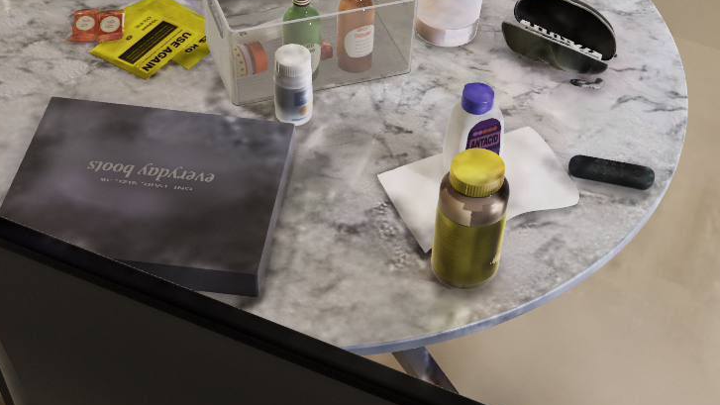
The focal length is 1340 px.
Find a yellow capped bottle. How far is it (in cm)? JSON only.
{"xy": [454, 246], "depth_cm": 148.4}
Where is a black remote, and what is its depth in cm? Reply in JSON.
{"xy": [592, 168], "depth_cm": 167.9}
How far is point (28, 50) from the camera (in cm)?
178.5
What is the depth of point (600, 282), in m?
2.553
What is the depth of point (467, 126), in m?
1.579
